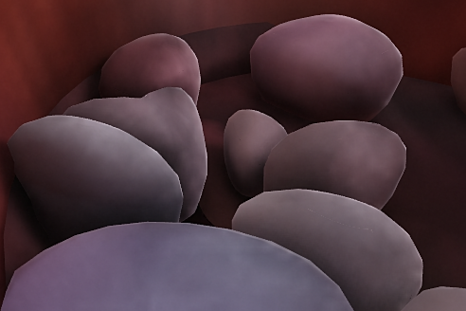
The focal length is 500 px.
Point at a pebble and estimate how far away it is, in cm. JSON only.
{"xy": [306, 72], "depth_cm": 15.5}
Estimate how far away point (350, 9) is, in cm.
20.0
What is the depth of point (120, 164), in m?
0.093
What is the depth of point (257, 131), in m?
0.126
